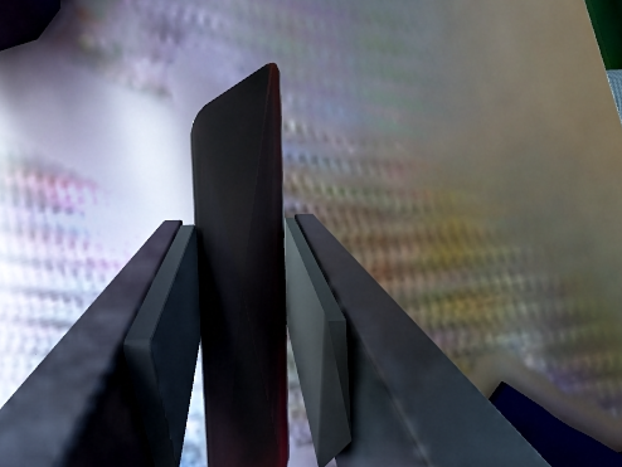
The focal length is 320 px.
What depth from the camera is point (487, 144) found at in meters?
0.147

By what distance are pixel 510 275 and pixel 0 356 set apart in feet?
0.631

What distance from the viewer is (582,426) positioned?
0.135m

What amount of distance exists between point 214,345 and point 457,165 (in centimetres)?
11.8

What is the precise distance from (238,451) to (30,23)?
16.0 centimetres

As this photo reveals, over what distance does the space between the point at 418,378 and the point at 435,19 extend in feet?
0.524

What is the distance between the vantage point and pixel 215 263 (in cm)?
6.8

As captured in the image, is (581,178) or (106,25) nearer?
(106,25)

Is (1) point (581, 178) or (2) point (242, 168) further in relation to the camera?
(1) point (581, 178)

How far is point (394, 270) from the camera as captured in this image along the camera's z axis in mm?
130

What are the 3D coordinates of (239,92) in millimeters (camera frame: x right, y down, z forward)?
(-18, -31, 76)

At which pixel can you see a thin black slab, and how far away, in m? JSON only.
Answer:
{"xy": [238, 378], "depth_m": 0.064}

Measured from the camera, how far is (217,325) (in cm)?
6.5

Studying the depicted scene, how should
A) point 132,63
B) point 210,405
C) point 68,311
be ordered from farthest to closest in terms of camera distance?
point 132,63 > point 68,311 > point 210,405

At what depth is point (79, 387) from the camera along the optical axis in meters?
0.023

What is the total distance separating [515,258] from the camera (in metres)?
0.141

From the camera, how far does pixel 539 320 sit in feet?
0.455

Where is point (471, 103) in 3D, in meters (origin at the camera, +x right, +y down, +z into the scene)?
(0.058, -0.048, 0.149)
